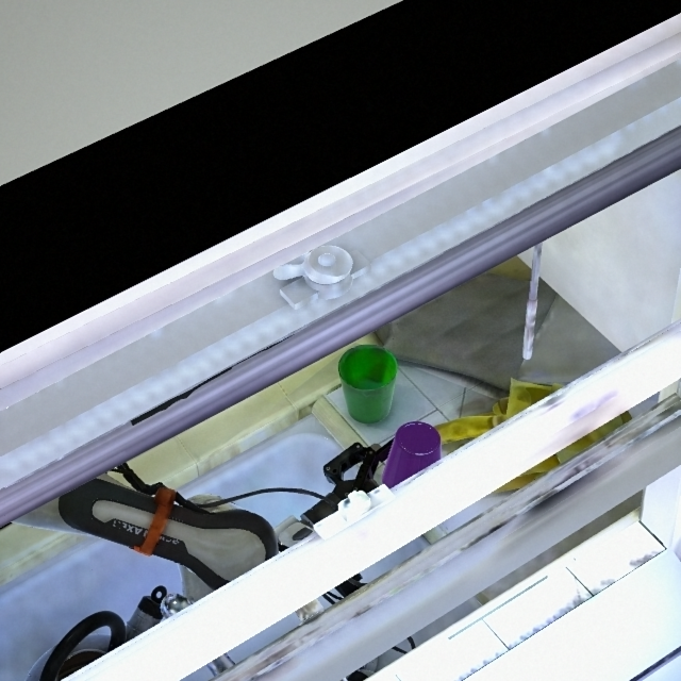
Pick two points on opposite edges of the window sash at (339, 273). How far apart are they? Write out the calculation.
Actual span ≈ 4.5 cm
Opposite edges: (324, 243), (354, 301)
Span in pixels = √((354 − 324)² + (301 − 243)²) = 65 px
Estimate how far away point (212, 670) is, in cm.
185.1
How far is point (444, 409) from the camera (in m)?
2.314
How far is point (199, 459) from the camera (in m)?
2.262
